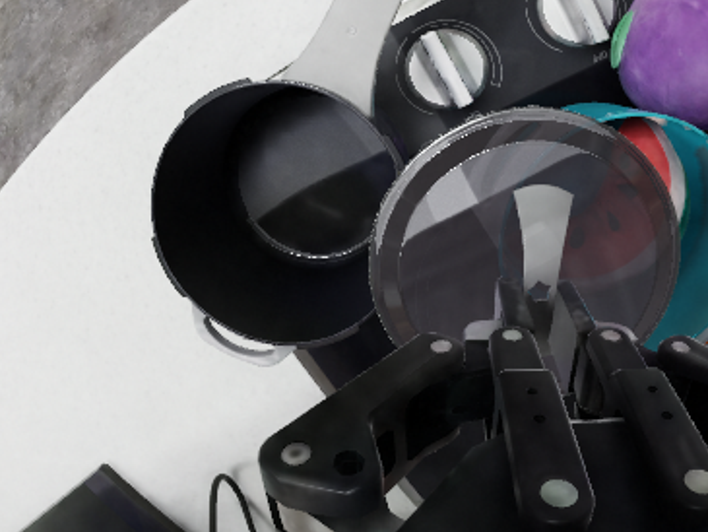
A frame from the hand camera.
Prompt: How far away from the viewer does the spot at <396, 400> sit (centimeters)? Round it.
Response: Close to 10 centimetres.

Prompt: Checking: how far is the hob knob seen at <571, 20> from my camera right now (centimeters)? Round it.
Response: It's 22 centimetres away.

Prompt: How far does the spot at <22, 412> lie from the point of view of this shot (centimeters)? Round it.
Response: 42 centimetres, roughly.

